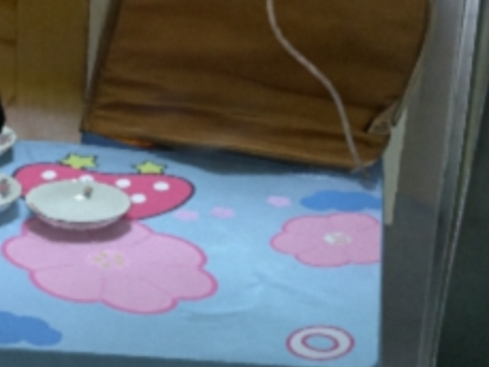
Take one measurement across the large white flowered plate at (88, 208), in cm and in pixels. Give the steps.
Physical size: about 11.4 cm
Opposite edges: (25, 204), (131, 204)
Size in the image = 131 - 25 = 106 px
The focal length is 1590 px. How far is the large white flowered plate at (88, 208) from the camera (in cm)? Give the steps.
Distance = focal length * physical size / size in the image = 1590 * 11.4 / 106 = 171.0 cm
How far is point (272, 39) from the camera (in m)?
1.941
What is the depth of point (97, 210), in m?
1.727
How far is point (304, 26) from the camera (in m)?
1.927
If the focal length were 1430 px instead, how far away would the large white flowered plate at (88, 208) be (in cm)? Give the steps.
Distance = focal length * physical size / size in the image = 1430 * 11.4 / 106 = 153.8 cm
